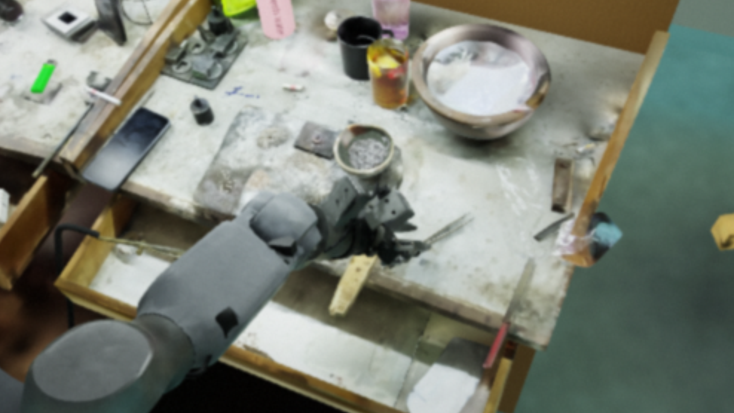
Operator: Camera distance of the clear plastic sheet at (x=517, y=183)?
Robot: Depth: 1.21m.
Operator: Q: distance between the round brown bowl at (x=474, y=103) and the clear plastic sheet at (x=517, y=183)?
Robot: Best guess: 0.15m.
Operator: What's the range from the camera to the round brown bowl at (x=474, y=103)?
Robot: Looks like 1.23m.
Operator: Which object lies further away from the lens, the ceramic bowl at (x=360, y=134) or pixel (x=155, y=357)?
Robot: The ceramic bowl at (x=360, y=134) is further.
